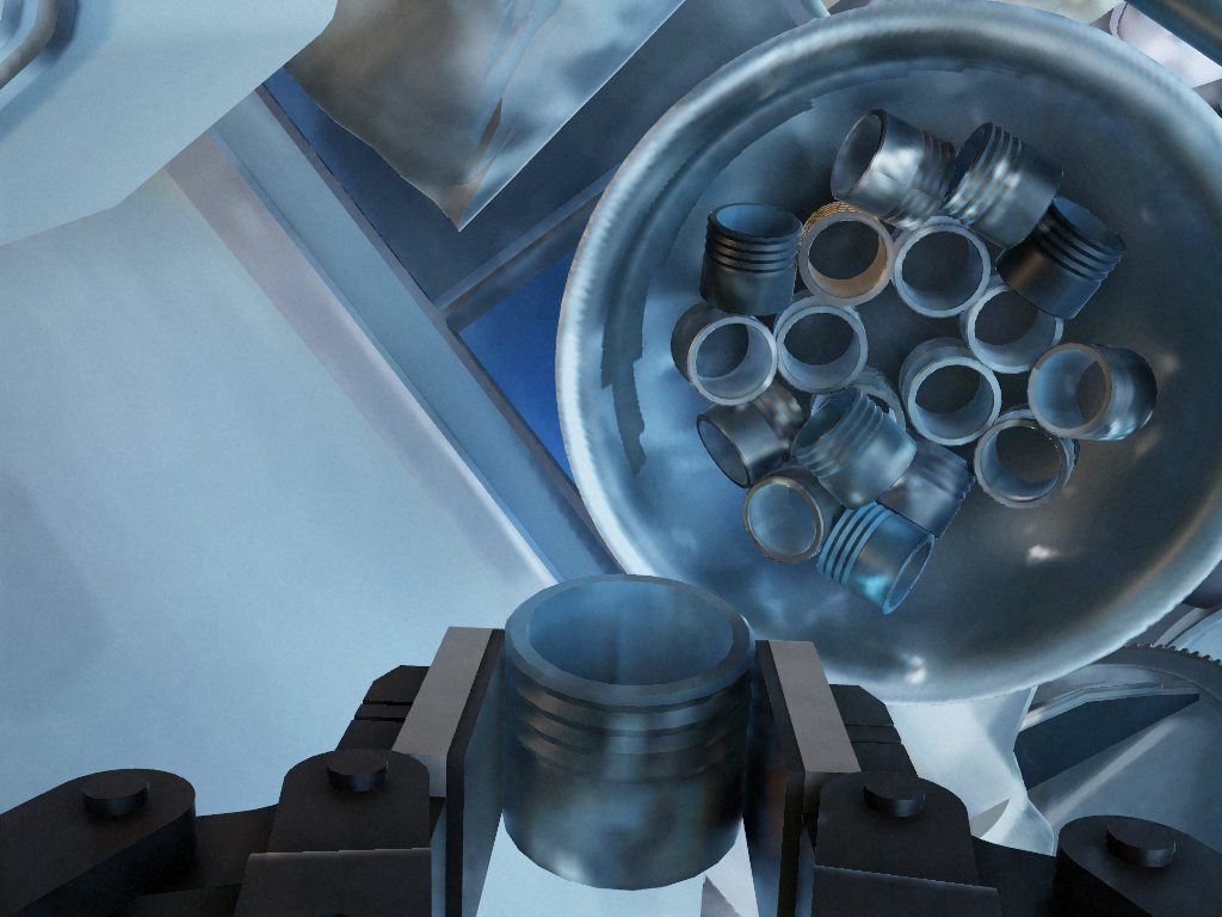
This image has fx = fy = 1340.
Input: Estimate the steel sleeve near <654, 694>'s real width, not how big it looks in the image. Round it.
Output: About 0.03 metres.
